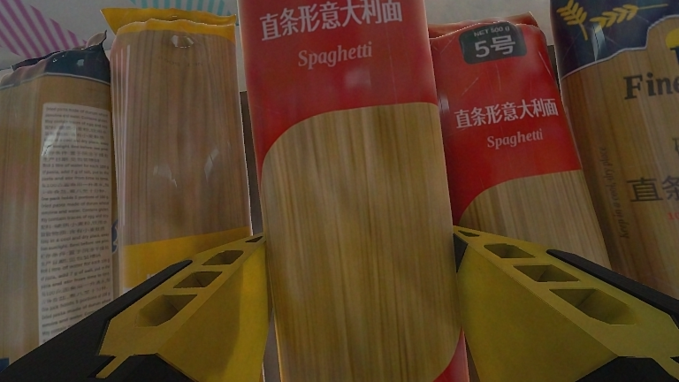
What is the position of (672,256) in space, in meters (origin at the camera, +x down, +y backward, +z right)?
(0.030, -0.089, 0.150)

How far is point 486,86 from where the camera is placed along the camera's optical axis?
0.11 m

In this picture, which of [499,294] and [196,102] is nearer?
[499,294]

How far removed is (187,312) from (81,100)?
0.539ft

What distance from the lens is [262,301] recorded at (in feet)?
0.26

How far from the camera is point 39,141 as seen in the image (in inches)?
4.31

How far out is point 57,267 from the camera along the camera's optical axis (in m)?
0.10

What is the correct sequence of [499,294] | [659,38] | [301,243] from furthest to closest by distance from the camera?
[659,38]
[301,243]
[499,294]

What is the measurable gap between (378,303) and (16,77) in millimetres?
242

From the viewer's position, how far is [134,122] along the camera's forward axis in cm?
10.4

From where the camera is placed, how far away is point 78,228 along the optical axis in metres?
0.11

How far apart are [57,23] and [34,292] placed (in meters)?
0.29

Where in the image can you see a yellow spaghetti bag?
[173, 164]

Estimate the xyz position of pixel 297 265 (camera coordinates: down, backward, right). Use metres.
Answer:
(0.029, -0.077, -0.016)

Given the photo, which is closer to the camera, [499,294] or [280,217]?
[499,294]

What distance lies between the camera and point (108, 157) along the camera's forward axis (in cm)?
12.4

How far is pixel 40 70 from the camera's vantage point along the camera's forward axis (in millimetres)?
117

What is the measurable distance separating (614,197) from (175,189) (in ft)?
0.72
